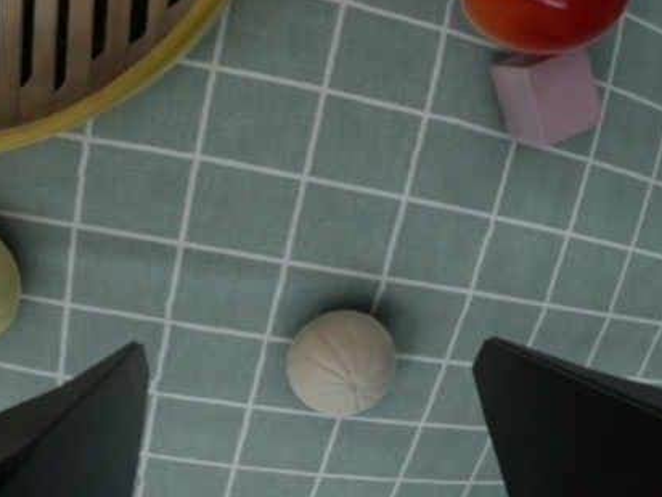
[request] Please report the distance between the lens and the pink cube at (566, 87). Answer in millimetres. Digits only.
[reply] 239
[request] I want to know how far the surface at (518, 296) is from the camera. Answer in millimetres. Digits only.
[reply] 305
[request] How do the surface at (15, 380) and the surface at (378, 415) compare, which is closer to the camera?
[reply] surface at (15, 380)
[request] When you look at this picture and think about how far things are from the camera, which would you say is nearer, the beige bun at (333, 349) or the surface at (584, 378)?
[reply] surface at (584, 378)
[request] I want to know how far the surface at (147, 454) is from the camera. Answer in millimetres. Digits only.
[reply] 292
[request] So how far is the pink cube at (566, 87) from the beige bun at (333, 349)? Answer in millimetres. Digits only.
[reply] 149
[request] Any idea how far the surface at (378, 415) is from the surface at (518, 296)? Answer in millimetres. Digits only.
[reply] 95
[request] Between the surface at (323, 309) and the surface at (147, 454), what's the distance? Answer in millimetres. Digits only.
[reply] 119
